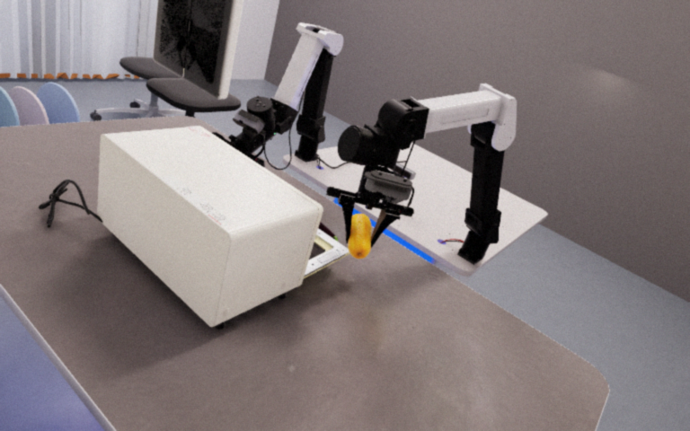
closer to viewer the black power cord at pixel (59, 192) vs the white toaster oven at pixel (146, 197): The white toaster oven
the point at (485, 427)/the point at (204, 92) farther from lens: The point at (204, 92)
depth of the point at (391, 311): 38.0 in
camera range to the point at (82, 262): 33.0 in
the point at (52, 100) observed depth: 80.7 in
